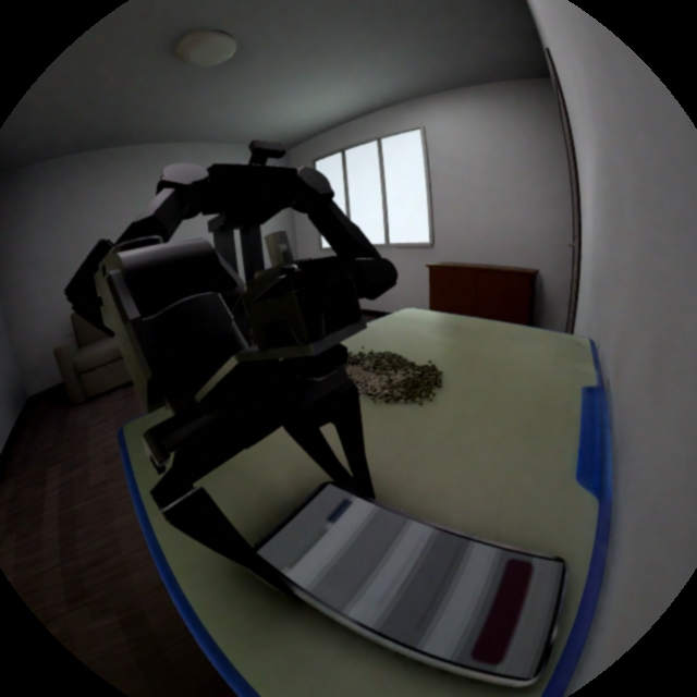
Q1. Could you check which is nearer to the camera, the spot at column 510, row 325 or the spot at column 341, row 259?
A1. spot at column 341, row 259

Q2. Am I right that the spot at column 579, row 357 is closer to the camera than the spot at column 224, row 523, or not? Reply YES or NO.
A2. NO

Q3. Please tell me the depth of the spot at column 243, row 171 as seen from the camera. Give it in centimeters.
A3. 58.8

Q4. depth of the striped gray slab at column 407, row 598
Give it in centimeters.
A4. 9.5

